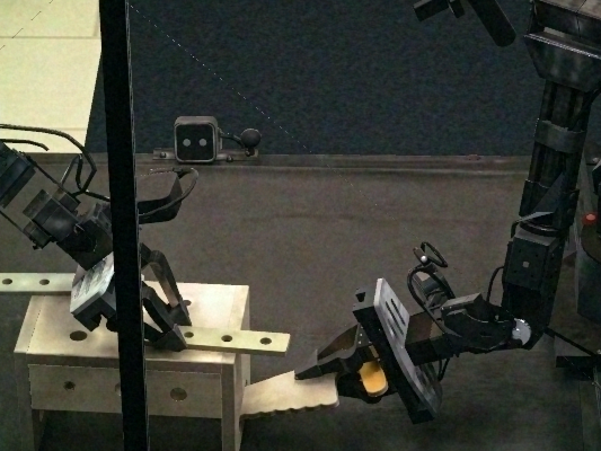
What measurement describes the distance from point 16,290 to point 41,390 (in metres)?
0.108

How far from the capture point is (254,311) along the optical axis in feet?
8.899

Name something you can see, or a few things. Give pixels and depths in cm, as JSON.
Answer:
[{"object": "saw", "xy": [268, 403], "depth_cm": 251.4}, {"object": "pale yellow strip", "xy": [252, 344], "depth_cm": 243.7}]

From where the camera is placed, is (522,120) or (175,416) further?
(522,120)

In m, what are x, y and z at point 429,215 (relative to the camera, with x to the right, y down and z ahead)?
(0.139, -0.010, 2.858)

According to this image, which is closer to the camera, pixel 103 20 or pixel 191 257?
pixel 103 20

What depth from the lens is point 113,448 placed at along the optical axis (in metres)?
2.527

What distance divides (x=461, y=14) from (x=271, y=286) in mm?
439

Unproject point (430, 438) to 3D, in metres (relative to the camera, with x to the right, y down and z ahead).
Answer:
(0.125, 0.204, 2.536)

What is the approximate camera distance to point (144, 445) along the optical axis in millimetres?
2220

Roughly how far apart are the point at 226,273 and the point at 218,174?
0.194m

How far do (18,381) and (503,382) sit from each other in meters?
0.486

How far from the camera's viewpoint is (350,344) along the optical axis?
8.260 ft

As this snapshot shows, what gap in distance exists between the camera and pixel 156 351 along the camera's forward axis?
244.0 centimetres

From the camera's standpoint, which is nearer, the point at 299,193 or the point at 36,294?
the point at 36,294

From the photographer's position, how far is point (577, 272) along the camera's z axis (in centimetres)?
263.9

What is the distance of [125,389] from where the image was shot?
7.177 ft

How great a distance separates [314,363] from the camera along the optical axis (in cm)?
250.7
